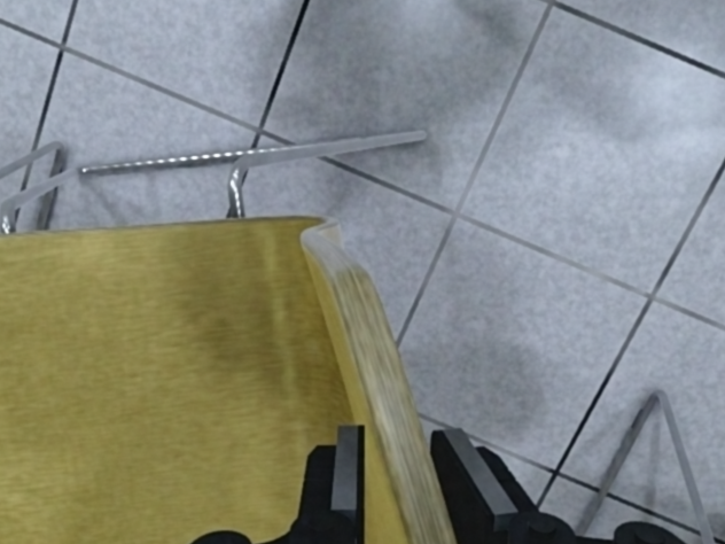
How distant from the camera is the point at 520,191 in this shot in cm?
91.2

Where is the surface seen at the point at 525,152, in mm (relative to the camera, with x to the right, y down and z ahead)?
(223, -163, 901)

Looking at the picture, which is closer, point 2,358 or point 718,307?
point 2,358

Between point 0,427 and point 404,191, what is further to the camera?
point 404,191

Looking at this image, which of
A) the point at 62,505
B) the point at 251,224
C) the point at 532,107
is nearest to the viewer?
the point at 251,224

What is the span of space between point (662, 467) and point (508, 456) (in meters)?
0.23

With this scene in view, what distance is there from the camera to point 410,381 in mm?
983

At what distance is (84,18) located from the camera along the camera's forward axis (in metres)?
0.91

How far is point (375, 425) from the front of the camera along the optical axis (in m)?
0.13

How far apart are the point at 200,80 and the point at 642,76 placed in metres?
0.60

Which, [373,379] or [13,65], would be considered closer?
[373,379]

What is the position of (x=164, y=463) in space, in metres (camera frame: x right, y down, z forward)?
(-0.166, 0.160, 0.548)

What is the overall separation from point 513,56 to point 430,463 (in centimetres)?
83.8

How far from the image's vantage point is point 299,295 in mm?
517

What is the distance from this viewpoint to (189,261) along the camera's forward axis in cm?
51.6

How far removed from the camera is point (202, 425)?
1.781 feet

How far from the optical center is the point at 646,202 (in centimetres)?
90.1

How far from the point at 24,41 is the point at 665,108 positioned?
884mm

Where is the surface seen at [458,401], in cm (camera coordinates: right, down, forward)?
(14.3, 19.4, 98.3)

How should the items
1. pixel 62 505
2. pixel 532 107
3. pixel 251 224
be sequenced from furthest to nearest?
pixel 532 107 > pixel 62 505 > pixel 251 224

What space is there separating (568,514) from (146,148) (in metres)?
0.84

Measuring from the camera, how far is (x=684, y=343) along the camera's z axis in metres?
0.94

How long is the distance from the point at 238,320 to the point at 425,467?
0.42m
